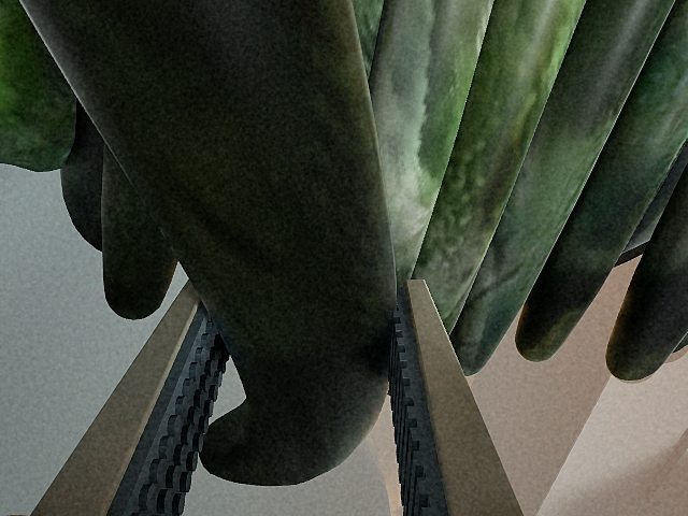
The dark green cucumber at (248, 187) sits 61 millimeters from the camera.
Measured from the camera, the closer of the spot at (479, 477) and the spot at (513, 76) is the spot at (479, 477).
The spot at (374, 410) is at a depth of 117 millimeters.
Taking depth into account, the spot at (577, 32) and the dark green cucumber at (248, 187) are 170 millimeters apart.
